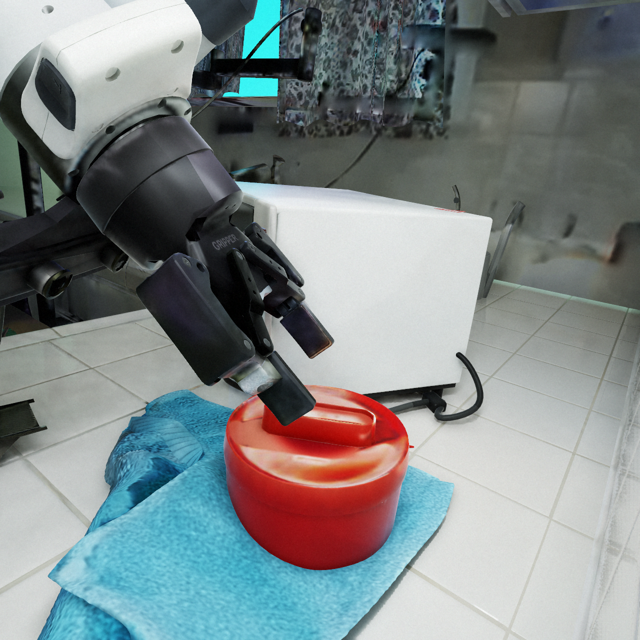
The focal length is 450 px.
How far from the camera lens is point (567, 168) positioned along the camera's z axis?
3.228 ft

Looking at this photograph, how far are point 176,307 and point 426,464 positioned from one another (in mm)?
267

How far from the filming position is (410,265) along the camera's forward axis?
16.23 inches

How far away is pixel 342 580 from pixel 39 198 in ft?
3.473

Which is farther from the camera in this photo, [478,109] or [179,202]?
[478,109]

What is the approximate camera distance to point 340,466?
10.46 inches

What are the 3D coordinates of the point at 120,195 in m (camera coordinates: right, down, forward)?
(-0.100, -0.063, 0.225)

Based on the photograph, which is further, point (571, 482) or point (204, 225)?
point (571, 482)

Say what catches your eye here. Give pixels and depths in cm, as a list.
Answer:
- red lidded container (360,452): 28.0 cm

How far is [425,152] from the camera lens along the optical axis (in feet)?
3.826

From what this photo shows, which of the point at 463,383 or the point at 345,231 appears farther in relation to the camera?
the point at 463,383

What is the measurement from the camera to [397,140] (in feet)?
3.957

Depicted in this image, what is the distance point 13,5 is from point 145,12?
7.7 cm

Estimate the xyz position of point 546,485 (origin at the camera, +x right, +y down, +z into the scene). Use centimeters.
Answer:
(18.5, 13.6, 36.6)

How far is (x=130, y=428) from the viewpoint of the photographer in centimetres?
38.3

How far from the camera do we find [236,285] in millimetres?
244

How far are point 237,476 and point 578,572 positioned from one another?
0.226 meters

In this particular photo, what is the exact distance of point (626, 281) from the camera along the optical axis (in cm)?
96.1
